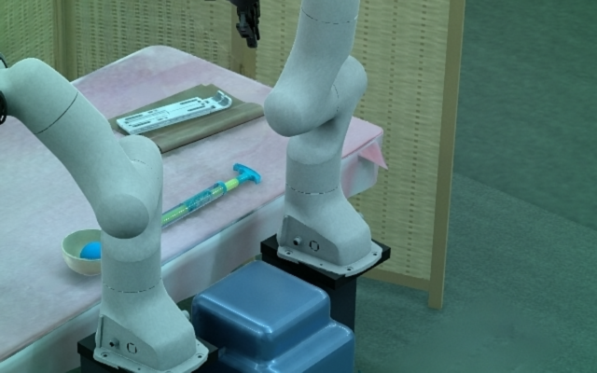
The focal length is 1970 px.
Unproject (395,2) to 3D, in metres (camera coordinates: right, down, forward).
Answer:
(0.238, -0.449, 4.808)

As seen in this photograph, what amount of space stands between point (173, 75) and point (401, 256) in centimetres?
86.1

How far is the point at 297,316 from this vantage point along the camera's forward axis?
3780 mm

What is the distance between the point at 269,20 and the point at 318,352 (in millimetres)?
1382

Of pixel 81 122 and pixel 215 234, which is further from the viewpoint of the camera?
pixel 215 234

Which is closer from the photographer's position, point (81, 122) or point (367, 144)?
point (81, 122)

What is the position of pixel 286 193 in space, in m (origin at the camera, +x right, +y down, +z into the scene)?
(-0.023, 0.014, 3.953)

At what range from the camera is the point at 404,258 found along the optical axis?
515.2 centimetres

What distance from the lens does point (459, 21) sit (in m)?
4.77

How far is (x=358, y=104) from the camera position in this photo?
16.348ft

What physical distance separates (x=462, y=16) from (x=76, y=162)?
61.78 inches

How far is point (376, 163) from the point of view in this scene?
444.3 cm

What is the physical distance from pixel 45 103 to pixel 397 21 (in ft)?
5.25

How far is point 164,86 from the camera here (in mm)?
4638

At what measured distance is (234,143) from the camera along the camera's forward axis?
4407 millimetres

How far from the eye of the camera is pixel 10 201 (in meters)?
4.16

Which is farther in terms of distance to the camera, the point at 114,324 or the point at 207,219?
the point at 207,219
